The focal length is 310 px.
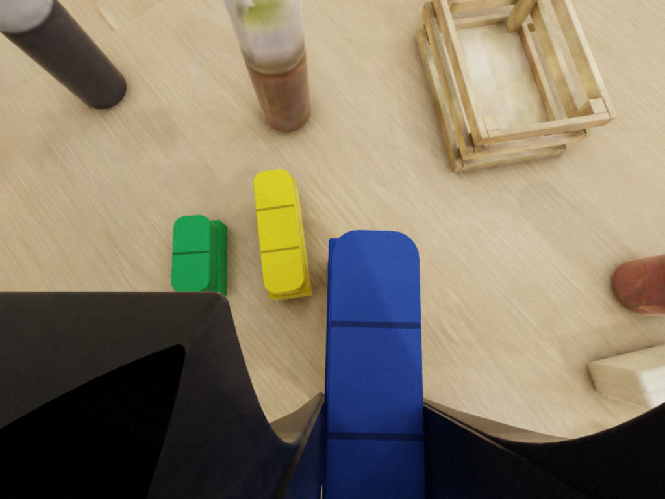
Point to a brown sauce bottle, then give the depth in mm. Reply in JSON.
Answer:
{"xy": [276, 57], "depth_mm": 215}

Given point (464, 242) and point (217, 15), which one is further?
point (217, 15)

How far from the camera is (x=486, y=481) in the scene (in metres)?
0.059

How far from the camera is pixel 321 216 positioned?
0.947ft

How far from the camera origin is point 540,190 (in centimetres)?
29.4

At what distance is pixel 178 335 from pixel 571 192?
367mm

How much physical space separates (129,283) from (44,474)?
0.300m

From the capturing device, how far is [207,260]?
0.240m

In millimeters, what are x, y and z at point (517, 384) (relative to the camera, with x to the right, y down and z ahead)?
(153, 112, 260)

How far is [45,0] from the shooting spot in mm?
223

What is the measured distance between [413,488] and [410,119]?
0.981 ft

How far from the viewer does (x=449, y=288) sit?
0.276 metres

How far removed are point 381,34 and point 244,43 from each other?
0.186 meters

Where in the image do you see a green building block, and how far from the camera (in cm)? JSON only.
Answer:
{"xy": [207, 245], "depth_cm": 24.2}

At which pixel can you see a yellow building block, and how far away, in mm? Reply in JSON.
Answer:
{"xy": [288, 255], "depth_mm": 223}

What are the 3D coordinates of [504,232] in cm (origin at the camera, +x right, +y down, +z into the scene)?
(15.7, -1.5, 28.6)

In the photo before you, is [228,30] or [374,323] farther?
[228,30]

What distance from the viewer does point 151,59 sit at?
1.055 feet

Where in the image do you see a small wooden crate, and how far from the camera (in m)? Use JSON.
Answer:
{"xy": [484, 81], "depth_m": 0.313}

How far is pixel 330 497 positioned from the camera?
3.48 inches

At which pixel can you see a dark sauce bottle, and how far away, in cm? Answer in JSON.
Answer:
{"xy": [99, 84], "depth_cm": 28.4}

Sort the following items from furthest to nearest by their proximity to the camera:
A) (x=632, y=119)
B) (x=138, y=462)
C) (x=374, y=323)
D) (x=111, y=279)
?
(x=632, y=119) > (x=111, y=279) > (x=374, y=323) > (x=138, y=462)
